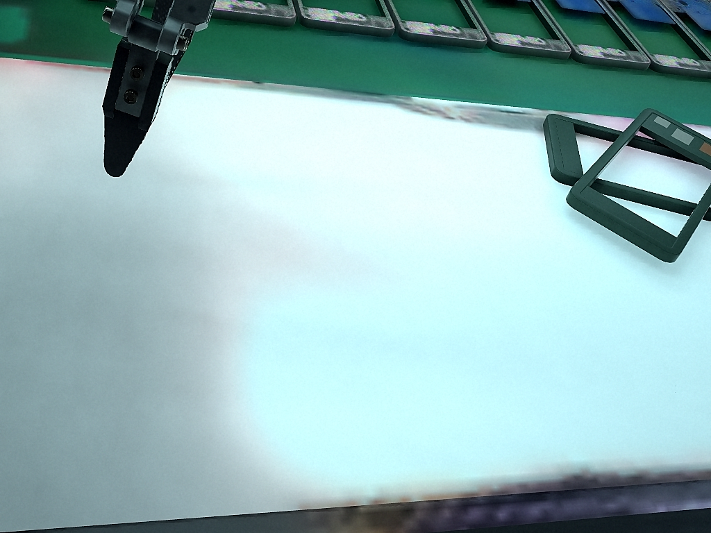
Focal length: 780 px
Estimate depth: the spot at [223, 30]. [cm] Reply in plain English. Roughly 55.8 centimetres from the viewpoint.
Which object lies further away from the lens, the spot at [622, 216] or the spot at [328, 3]? Reply in plain English. The spot at [328, 3] is farther.
Which of the spot at [342, 66] or the spot at [696, 75] is the shorter distance from the camera? Reply in plain English. The spot at [342, 66] is closer.
Range to the spot at [353, 89]? [cm] Reply in plain English. The spot at [353, 89] sits about 54.3 centimetres away.
